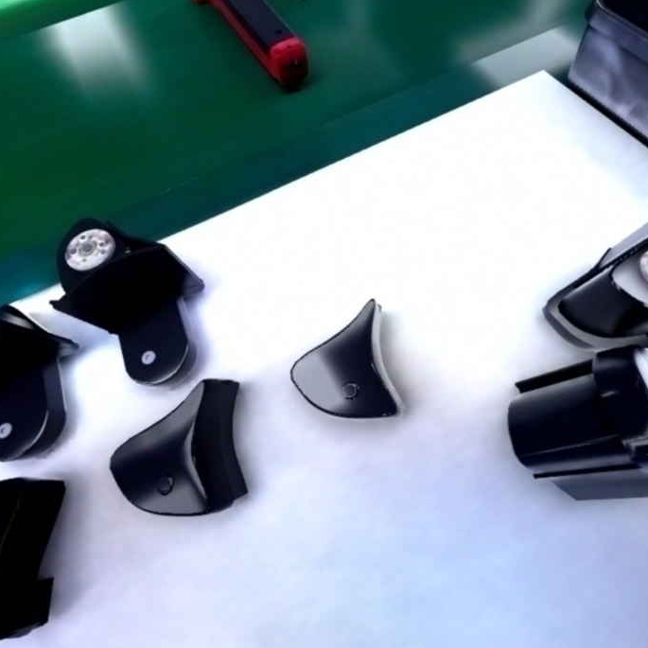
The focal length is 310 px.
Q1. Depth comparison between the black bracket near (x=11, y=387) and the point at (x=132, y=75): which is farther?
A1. the point at (x=132, y=75)

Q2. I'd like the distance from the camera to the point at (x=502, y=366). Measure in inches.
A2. 7.5 inches

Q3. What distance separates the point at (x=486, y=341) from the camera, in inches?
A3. 7.8 inches

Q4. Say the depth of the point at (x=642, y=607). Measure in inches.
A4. 5.9 inches

